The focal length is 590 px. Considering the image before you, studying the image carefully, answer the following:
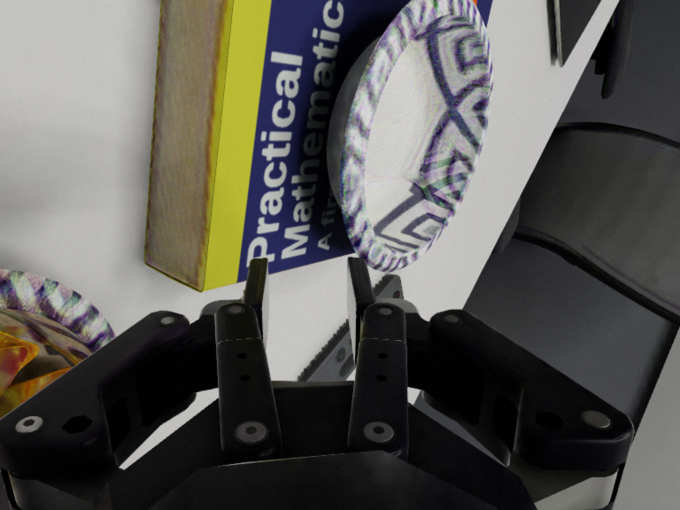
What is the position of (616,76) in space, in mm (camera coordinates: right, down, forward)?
(669, -433, 1484)

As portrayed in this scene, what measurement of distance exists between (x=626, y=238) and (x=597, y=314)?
1.211 ft

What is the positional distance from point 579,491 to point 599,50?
156.0 cm

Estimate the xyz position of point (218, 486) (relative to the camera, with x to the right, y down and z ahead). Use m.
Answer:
(-0.017, 0.031, 0.079)

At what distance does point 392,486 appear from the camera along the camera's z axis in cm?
7.9

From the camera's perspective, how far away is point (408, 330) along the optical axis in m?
0.170

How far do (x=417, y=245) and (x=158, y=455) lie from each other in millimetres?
255

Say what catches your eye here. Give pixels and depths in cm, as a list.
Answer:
- patterned empty bowl [433, 104]: 37.5 cm

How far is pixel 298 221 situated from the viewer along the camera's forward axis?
12.29 inches

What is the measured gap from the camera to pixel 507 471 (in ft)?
0.388

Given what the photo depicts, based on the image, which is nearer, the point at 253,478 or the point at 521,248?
the point at 253,478

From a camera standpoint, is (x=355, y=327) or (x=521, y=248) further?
(x=521, y=248)

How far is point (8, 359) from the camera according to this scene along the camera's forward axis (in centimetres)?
22.2

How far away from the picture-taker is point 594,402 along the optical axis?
0.133 meters

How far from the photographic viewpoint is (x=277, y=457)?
0.114 metres

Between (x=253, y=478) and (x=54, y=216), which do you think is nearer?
(x=253, y=478)

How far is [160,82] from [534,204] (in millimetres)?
1274

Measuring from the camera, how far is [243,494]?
78mm
